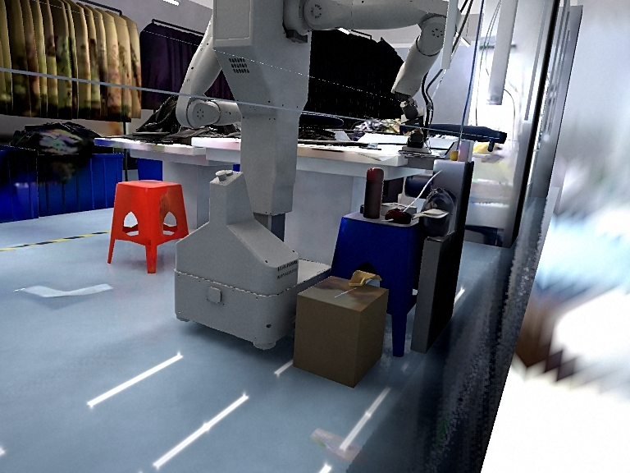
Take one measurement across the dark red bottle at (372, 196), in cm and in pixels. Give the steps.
True span ≈ 20.6 cm
Edge pixels: (370, 219), (376, 167)
Span in the image = √((376 - 370)² + (219 - 167)²) = 52 px
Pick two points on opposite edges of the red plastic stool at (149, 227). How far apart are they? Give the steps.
True span ≈ 47.9 cm
Edge pixels: (146, 259), (155, 180)
Span in the image = √((155 - 146)² + (259 - 180)²) = 80 px
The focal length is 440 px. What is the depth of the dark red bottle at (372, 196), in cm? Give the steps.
Depth = focal length × true span / span in the image = 440 × 20.6 / 52 = 174.3 cm
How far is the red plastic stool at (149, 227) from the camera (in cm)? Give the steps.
Depth = focal length × true span / span in the image = 440 × 47.9 / 80 = 263.4 cm
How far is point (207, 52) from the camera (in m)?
1.689
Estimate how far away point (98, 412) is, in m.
1.277
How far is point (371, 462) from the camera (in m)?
1.154
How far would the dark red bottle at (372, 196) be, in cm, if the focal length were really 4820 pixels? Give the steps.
Depth = focal length × true span / span in the image = 4820 × 20.6 / 52 = 1909.5 cm
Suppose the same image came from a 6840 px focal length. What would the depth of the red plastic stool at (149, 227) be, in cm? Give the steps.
Depth = focal length × true span / span in the image = 6840 × 47.9 / 80 = 4095.4 cm
